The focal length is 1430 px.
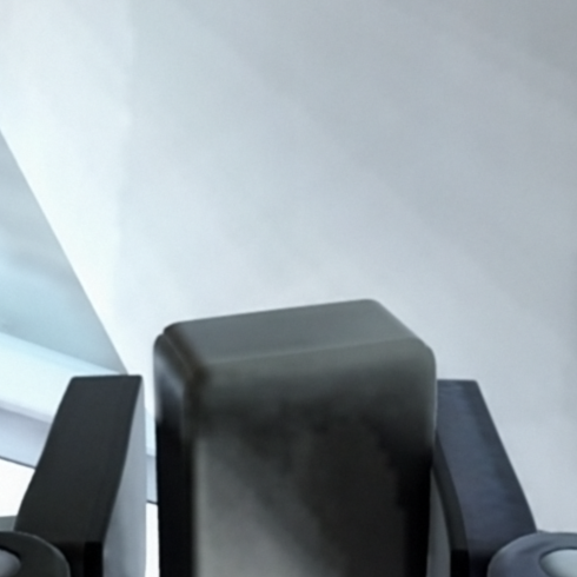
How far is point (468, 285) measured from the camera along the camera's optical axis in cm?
21.3

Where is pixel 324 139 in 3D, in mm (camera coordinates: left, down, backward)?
(-7, -28, -267)

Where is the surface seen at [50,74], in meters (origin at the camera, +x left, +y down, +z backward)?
(0.096, -0.086, -0.572)

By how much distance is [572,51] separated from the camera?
176 millimetres

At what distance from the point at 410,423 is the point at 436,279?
0.111 m

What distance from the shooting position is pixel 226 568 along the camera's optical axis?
0.114 m

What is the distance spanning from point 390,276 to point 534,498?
5.6 centimetres

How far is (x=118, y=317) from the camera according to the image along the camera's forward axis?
19.41 inches

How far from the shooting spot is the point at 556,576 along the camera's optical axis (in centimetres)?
9.4

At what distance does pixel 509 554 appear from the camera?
97 mm

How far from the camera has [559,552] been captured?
0.097 meters

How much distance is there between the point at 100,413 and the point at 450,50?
0.102 m

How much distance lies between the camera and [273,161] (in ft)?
0.982

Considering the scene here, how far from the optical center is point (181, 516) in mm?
113

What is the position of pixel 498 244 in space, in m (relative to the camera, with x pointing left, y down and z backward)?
(-0.030, -0.006, -0.202)
